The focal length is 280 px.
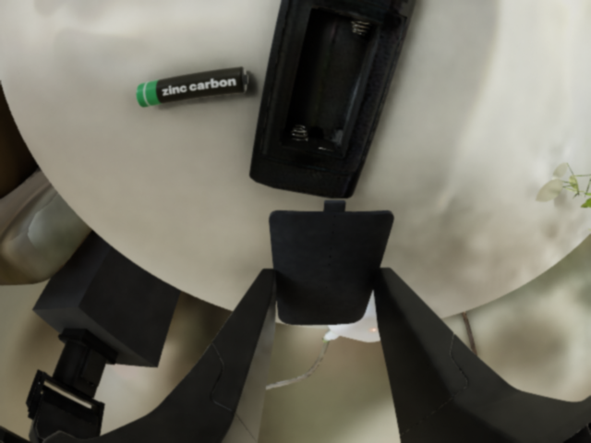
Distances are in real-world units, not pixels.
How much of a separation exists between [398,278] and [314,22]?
8.8cm

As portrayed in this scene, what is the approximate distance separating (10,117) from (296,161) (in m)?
0.664

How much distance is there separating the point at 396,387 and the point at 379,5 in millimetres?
113

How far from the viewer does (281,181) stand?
3.91 inches

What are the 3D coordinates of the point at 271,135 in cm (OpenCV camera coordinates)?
(-0.8, -2.9, 9.1)

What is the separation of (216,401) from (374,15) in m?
0.106

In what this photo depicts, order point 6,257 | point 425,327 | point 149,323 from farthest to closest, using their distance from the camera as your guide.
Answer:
point 149,323 → point 6,257 → point 425,327

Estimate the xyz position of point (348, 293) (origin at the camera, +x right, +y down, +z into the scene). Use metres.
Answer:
(0.019, 0.025, 0.095)

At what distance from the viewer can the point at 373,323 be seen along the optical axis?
6.44 inches

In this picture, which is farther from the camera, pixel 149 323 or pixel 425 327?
pixel 149 323

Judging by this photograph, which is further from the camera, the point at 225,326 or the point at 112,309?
the point at 112,309

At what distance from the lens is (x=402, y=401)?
0.066 meters

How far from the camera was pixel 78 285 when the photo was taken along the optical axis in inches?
9.74

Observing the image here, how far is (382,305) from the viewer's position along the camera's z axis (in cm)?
8.3

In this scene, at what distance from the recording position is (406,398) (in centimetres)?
6.3

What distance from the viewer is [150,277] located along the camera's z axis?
345 mm

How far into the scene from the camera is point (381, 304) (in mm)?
84

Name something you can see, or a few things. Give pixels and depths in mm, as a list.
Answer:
- leafy plant [548, 191]: 101 mm
- matte black remote [330, 84]: 90 mm
- matte black battery cover [319, 253]: 82 mm
- charging cable [331, 336]: 204 mm
